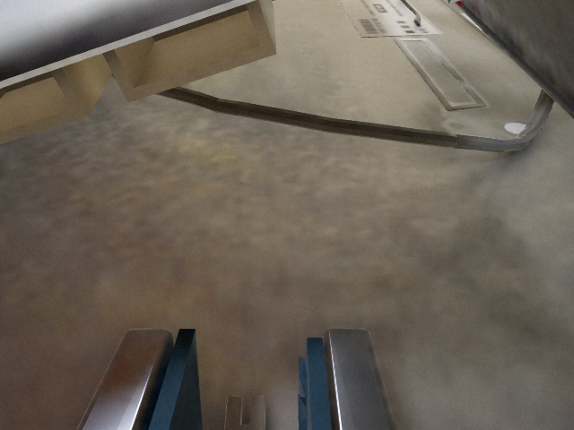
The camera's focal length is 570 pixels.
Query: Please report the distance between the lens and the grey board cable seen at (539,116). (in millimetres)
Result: around 179mm
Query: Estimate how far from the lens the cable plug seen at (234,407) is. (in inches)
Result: around 3.6in
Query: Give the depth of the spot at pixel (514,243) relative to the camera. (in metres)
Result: around 0.134m
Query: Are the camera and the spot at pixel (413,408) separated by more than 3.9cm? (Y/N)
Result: Y
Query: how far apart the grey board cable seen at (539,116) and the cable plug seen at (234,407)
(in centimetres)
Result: around 13.7cm
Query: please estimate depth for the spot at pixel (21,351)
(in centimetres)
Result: around 10.6cm
